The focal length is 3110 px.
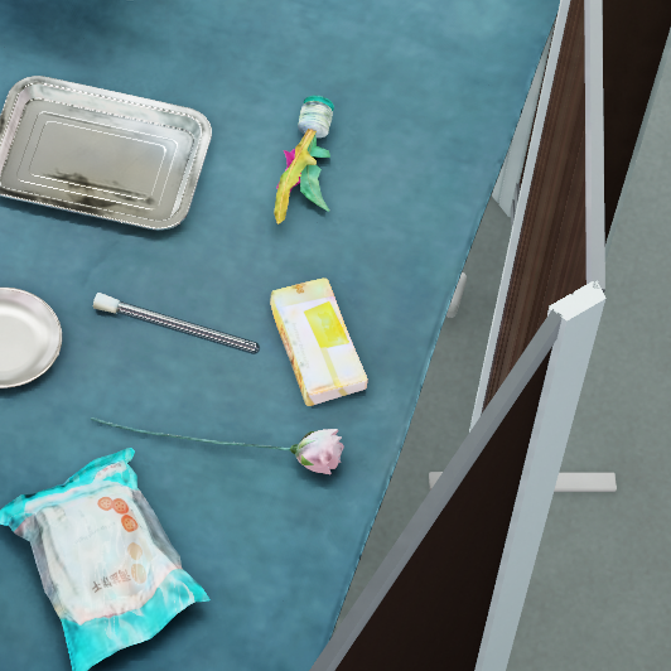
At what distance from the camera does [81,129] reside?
3699mm

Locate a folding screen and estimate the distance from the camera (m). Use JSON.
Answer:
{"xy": [458, 575], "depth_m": 2.523}

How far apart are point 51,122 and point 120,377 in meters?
0.37

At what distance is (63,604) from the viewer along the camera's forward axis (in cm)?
331.3

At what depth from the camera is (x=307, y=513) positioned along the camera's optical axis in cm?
343.3

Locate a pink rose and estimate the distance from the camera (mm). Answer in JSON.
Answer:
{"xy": [315, 450], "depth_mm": 3429}

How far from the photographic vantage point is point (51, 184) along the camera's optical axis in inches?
143.77

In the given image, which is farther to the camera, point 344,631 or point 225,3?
point 225,3

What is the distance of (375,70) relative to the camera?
148.82 inches

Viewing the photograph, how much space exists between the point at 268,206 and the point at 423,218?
0.18 metres

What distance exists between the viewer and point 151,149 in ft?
12.10

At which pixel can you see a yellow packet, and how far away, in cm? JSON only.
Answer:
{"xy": [326, 350], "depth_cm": 352.8}

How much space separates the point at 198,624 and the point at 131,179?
59.3 cm

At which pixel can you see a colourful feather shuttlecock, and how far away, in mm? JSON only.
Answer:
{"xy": [307, 168], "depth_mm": 3670}

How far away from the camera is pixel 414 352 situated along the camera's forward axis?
3559 millimetres

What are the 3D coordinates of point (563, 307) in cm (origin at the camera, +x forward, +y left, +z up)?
(236.9, -17.3, 2.2)

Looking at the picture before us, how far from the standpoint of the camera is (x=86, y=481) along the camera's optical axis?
3405 millimetres

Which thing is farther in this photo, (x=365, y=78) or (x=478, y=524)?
(x=365, y=78)

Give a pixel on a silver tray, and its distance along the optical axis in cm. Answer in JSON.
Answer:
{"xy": [44, 134], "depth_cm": 369.1}

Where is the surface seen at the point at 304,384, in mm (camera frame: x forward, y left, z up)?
(3502, 35, -55)

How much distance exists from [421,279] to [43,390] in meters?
0.46

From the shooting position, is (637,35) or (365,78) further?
(365,78)
